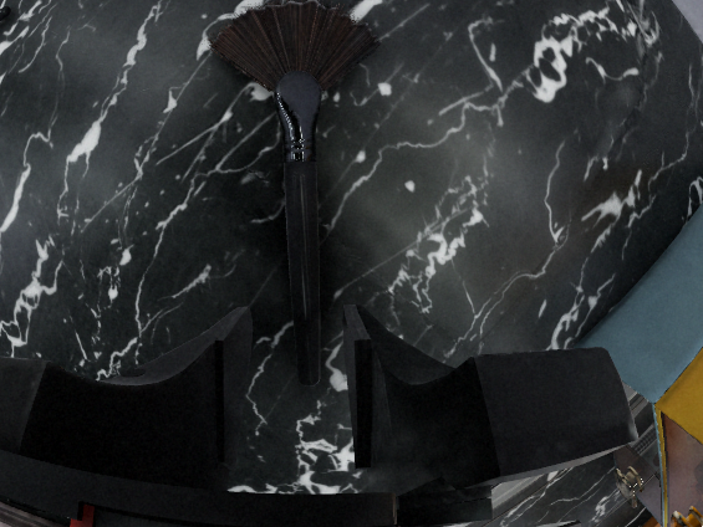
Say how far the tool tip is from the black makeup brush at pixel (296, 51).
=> 11.1 centimeters
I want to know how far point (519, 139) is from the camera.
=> 15.4 centimeters
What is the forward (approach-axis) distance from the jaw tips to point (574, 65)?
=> 10.9 centimeters
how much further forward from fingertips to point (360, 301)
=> 2.0 centimeters
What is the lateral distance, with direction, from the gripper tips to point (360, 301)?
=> 2.8 centimeters to the right
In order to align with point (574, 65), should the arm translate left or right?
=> right
